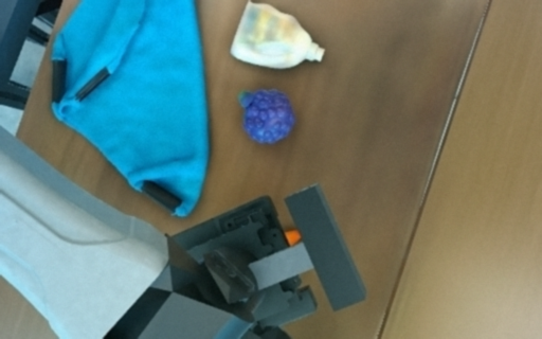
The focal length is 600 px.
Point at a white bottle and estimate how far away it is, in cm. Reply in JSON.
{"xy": [259, 33], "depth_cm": 63.8}
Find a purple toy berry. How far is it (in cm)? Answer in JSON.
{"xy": [264, 107], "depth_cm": 61.7}
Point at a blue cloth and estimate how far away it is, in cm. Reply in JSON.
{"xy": [136, 55], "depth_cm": 65.5}
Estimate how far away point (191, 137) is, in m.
0.653
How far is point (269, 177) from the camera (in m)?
0.661
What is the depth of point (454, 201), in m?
0.542
